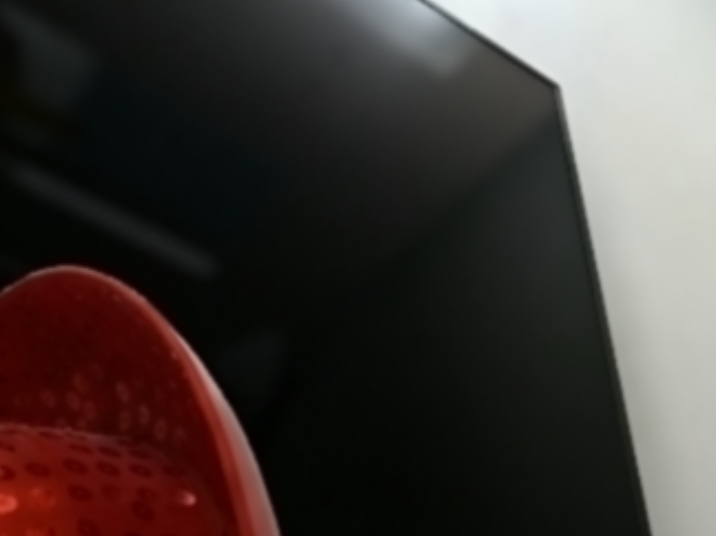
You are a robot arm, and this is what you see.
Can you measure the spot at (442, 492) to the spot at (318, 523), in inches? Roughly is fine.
About 4 inches.

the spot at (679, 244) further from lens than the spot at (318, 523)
Yes.

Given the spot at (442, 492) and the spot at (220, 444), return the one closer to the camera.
The spot at (220, 444).

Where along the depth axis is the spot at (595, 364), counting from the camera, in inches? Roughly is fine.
About 31 inches.

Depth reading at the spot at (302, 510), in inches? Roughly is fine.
About 20 inches.

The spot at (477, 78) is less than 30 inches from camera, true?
No.

